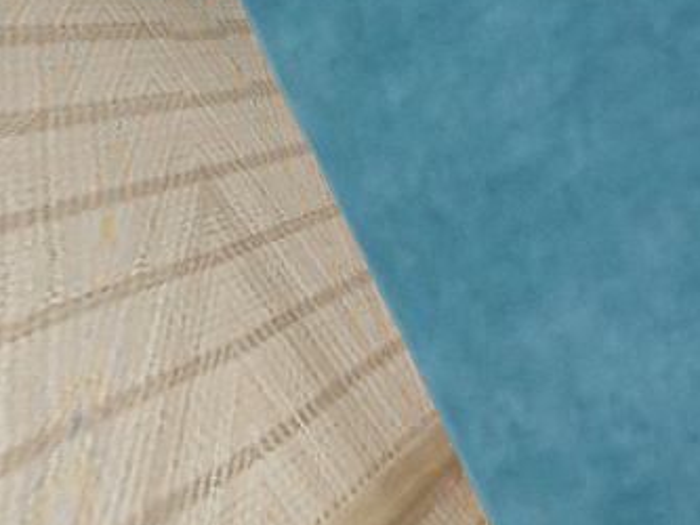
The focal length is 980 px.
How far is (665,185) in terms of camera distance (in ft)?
1.556

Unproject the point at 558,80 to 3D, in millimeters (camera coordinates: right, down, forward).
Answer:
(107, -93, 489)

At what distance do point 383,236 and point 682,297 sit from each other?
0.171 m

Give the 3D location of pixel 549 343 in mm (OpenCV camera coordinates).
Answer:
(109, 44, 526)

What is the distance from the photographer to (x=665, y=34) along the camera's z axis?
0.457 m

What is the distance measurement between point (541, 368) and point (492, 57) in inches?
6.72

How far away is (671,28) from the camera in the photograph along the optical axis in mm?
455

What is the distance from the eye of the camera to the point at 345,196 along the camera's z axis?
56.8 centimetres

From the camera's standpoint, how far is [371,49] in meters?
0.538

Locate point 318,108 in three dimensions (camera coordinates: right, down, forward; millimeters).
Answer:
(-17, -89, 563)

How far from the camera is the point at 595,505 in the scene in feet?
1.755

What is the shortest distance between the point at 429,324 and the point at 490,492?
10.4 cm

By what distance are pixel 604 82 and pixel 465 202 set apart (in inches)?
4.00

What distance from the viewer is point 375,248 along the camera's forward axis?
22.30 inches

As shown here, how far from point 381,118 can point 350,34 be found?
0.050 meters

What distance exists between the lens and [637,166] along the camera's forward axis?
0.479 m

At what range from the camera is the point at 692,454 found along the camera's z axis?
0.500m
